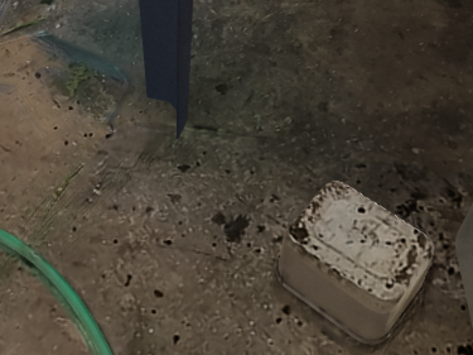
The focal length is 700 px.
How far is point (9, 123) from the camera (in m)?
1.035
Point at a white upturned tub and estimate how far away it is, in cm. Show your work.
Location: (324, 249)
Edge pixels: (296, 218), (412, 303)
Span in the image = √((412 - 296)² + (303 - 218)²) = 144 px
Real span ≈ 17.1 cm
Depth = focal length × real span / span in the image = 700 × 17.1 / 144 = 83.1 cm
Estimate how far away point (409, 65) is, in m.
1.035
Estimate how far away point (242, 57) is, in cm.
106.8
